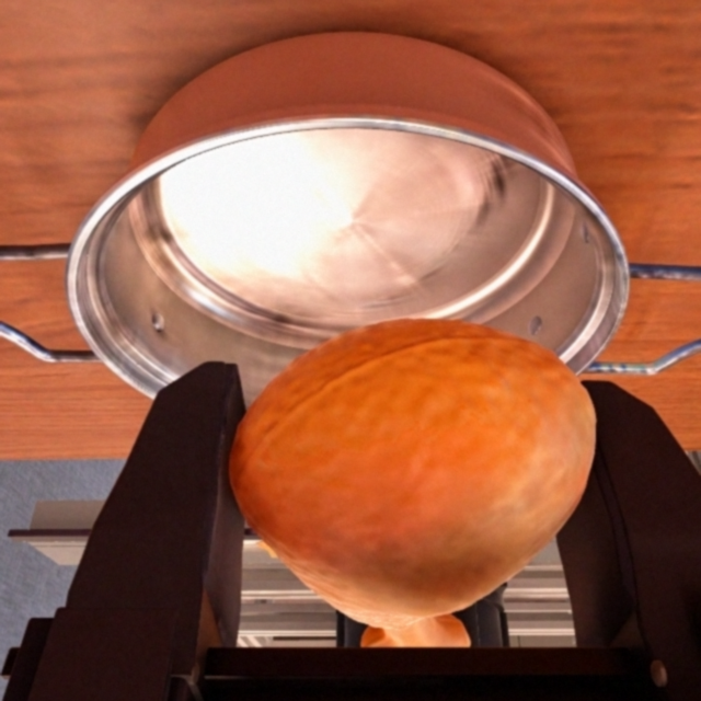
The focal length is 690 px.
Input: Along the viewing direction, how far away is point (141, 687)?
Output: 71 mm or so.
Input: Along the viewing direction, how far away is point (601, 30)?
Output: 110 mm or so.
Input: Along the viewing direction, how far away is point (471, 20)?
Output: 108 mm or so.
